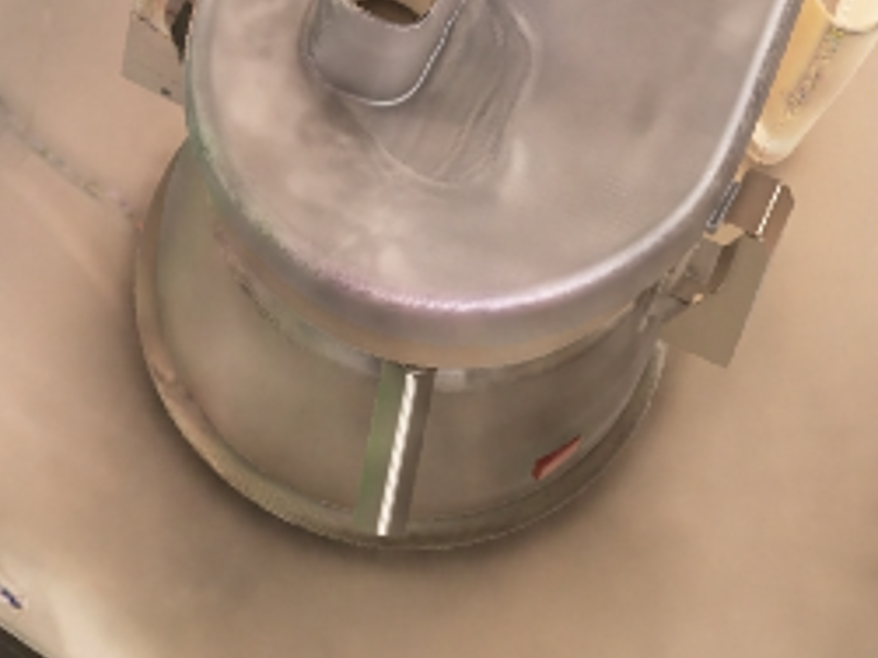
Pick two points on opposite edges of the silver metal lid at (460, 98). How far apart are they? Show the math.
Physical span ~ 20.6 cm
Endpoints: (182, 98), (769, 98)
Span in the image = 769 - 182 = 587 px
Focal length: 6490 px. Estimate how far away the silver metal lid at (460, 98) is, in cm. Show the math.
Depth = focal length * physical span / span in the image = 6490 * 20.6 / 587 = 227.8 cm
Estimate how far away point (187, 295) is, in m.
2.427
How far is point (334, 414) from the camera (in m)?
2.399
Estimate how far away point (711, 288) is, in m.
2.421
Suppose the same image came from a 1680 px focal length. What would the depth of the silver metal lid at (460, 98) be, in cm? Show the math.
Depth = focal length * physical span / span in the image = 1680 * 20.6 / 587 = 59.0 cm
